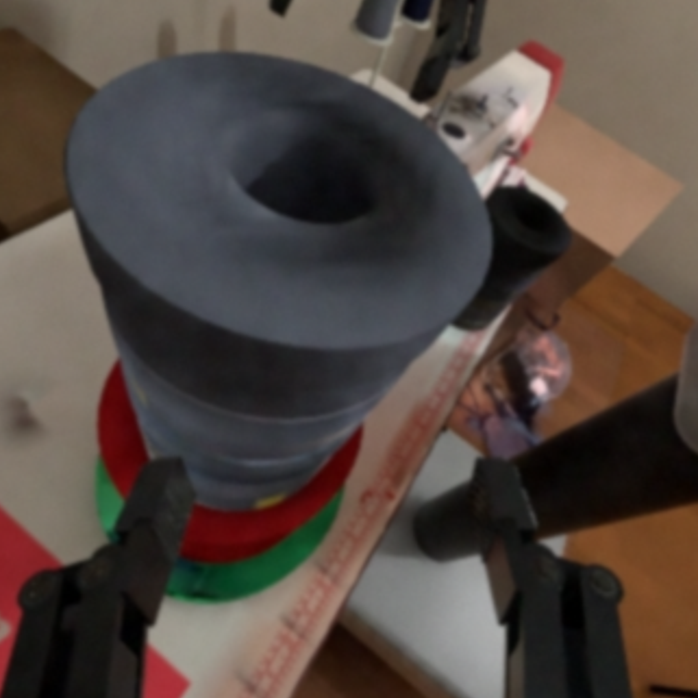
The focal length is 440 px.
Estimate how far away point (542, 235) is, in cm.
51.7
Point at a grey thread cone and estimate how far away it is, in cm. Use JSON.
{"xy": [370, 16], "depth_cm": 75.5}
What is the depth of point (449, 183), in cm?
15.3
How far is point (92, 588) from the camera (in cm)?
8.3
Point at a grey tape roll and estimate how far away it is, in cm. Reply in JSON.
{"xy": [220, 183], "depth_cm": 12.0}
